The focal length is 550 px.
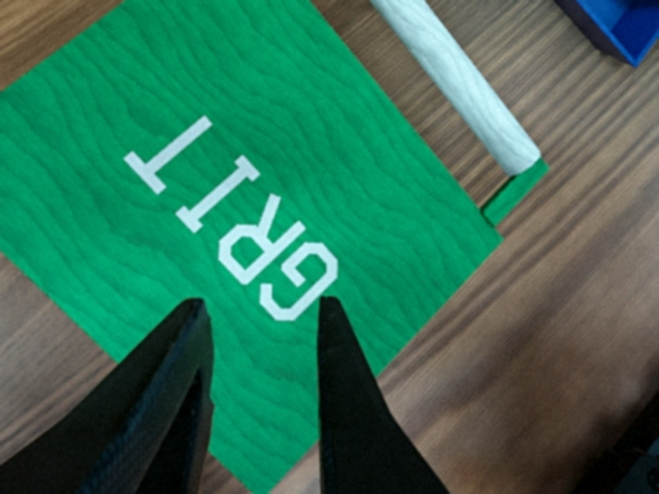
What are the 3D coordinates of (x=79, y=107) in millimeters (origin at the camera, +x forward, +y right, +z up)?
(170, -78, 43)

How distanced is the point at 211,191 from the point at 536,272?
0.654ft

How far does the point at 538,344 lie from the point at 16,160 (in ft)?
0.867

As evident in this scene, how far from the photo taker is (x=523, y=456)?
0.298 metres

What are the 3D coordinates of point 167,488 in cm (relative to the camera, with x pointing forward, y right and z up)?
(8.5, -2.5, -3.8)

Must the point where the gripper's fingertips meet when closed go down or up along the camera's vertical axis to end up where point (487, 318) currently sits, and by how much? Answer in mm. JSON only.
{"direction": "down", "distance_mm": 24}

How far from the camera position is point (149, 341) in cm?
8.2

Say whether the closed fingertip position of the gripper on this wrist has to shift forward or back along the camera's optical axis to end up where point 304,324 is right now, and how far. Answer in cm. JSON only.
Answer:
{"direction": "forward", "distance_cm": 8.9}

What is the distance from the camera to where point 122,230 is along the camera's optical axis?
6.80 inches

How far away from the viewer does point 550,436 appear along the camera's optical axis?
30.4 cm

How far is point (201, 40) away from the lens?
0.181 meters

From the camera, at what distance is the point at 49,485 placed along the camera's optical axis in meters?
0.054

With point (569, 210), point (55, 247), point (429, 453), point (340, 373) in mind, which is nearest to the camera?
point (340, 373)

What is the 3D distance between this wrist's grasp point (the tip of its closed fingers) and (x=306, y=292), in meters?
0.090

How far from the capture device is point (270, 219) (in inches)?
7.33

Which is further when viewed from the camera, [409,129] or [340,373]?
[409,129]

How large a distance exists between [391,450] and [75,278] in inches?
5.49

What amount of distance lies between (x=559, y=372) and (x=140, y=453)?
288 mm

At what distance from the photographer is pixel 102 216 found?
171 millimetres

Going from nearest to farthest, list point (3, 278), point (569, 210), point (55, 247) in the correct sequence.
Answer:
point (55, 247), point (3, 278), point (569, 210)

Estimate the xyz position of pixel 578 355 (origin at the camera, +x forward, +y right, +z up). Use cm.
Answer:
(31.0, 14.1, -6.2)

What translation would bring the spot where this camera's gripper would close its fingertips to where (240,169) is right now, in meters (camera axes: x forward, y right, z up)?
(0.084, -0.018, 0.041)

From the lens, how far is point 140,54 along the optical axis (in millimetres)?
176

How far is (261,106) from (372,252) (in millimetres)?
64

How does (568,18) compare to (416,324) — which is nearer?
(416,324)
